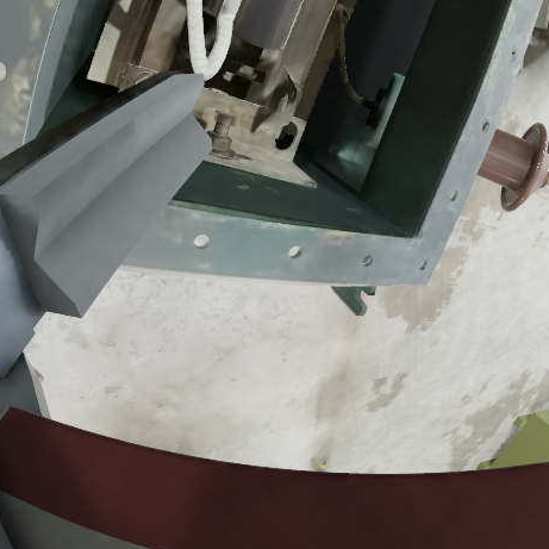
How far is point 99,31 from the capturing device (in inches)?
31.82

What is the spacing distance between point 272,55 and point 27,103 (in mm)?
289

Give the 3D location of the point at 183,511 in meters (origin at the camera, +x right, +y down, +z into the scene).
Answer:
(-0.004, 0.011, 0.018)

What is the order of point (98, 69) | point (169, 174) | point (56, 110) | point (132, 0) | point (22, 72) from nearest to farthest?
point (169, 174) < point (22, 72) < point (56, 110) < point (132, 0) < point (98, 69)

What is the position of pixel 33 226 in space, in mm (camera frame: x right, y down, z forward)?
(-31, -4, 52)

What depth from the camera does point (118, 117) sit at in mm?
71

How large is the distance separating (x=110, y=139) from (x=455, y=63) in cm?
34.3

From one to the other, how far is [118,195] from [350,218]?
28.9cm

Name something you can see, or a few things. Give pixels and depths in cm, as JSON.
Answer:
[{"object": "bent white tube", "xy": [198, 45], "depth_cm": 28.2}]

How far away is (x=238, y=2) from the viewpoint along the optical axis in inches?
11.81

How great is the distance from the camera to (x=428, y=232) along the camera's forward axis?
13.83 inches

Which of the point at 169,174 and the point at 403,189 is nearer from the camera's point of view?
the point at 169,174

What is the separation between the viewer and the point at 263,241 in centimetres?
28.4

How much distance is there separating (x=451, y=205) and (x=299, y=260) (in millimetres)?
146

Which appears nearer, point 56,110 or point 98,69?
point 56,110

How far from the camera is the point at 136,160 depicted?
0.080m

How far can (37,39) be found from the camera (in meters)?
0.170

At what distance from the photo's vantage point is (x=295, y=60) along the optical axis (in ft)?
1.279
